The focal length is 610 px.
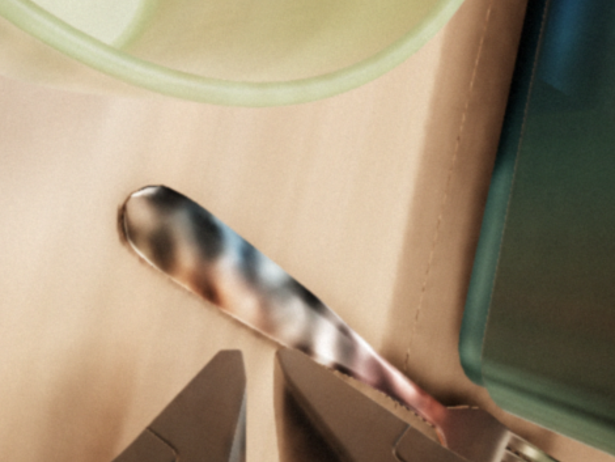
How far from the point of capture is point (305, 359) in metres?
0.10

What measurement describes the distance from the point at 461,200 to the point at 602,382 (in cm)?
6.5

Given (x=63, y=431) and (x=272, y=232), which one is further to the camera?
(x=272, y=232)

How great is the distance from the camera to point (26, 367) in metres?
0.12

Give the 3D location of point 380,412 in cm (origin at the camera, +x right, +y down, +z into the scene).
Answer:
(0.9, 2.3, 7.8)

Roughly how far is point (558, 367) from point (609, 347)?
14 mm

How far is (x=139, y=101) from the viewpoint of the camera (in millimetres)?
134

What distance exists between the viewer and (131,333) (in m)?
0.14

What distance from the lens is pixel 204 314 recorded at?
0.15 meters

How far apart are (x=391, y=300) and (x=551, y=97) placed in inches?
2.98

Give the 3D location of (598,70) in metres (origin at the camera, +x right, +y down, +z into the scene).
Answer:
(0.079, -0.045, 0.178)

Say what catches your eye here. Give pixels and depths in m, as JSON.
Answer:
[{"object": "metal fork", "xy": [268, 292], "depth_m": 0.153}]

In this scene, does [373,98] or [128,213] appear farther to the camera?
[373,98]

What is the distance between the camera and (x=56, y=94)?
123mm

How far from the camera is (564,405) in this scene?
169 mm

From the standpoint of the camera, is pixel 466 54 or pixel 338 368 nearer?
pixel 338 368

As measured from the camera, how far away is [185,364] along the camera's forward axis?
0.477ft
